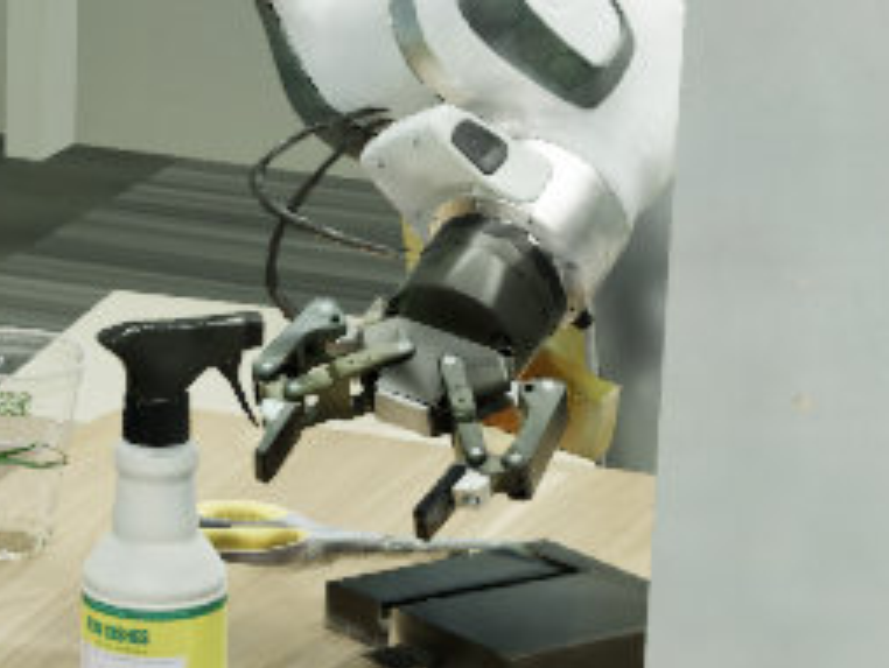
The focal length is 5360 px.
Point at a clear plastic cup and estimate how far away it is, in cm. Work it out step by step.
Pixel: (19, 382)
Opposite edges: (3, 328), (3, 563)
Span in pixels = 563 − 328 = 235 px
Actual span ≈ 13.3 cm
Depth = focal length × actual span / span in pixels = 5360 × 13.3 / 235 = 303.4 cm
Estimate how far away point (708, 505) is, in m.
2.401
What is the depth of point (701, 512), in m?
2.404
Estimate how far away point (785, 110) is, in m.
2.331
